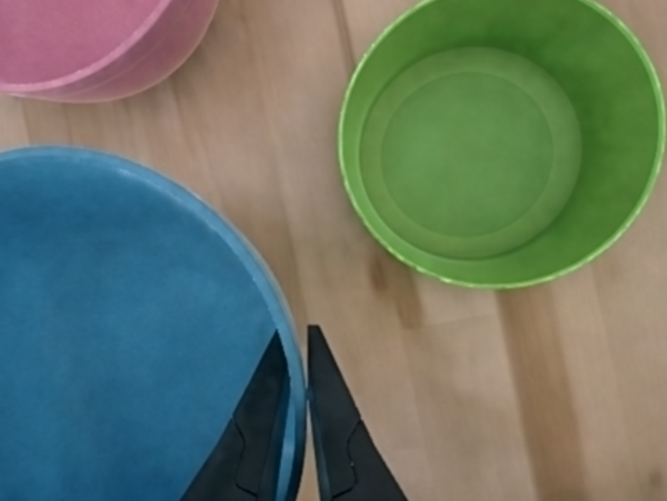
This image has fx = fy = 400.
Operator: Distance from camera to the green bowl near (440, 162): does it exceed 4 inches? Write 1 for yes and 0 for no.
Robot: 1
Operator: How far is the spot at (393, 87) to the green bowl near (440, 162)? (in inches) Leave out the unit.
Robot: 1.7
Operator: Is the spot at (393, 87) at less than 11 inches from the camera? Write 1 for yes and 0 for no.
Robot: 1
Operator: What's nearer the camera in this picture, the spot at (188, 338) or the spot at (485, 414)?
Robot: spot at (188, 338)
